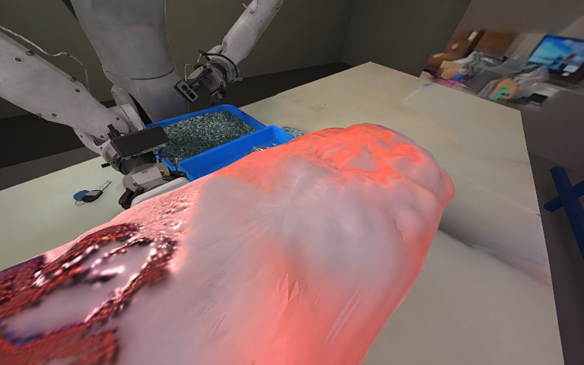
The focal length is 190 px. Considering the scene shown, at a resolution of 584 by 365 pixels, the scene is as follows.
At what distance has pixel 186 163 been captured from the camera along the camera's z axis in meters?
0.553

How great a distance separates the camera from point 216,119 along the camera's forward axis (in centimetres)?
79.3

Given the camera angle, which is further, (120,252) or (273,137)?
(273,137)

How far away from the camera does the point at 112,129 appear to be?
280 mm

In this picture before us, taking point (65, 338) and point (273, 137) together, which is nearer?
point (65, 338)

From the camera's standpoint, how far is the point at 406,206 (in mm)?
195

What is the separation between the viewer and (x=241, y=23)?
2.119ft

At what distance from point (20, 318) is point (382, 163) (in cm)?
30.2

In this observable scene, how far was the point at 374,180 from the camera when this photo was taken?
206mm

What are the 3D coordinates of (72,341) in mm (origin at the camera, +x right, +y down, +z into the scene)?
(-111, 81, 99)

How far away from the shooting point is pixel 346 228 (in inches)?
6.28

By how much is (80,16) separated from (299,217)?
0.816 m

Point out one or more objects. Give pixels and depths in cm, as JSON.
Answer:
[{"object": "key", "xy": [85, 197], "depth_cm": 49.2}, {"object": "blue tray", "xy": [221, 107], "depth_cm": 86.2}]

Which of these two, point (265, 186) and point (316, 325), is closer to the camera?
point (316, 325)

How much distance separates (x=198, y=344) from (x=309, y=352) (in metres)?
0.059

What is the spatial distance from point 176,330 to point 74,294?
0.215 feet

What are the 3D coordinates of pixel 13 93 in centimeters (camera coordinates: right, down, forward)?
(-40.6, -13.0, 28.4)

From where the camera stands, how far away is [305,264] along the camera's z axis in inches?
5.24
